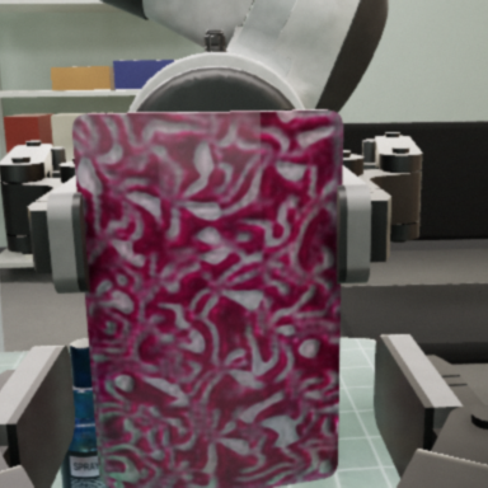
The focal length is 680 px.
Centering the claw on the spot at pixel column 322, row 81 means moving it 53 millimeters to the right and 64 millimeters up.
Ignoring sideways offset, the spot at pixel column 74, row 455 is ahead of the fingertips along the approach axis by 225 millimeters.
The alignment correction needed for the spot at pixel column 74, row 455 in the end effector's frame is 91 millimeters to the left and 151 millimeters down.
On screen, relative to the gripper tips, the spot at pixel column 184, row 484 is lower.
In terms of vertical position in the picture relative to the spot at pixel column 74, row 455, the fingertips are further up.
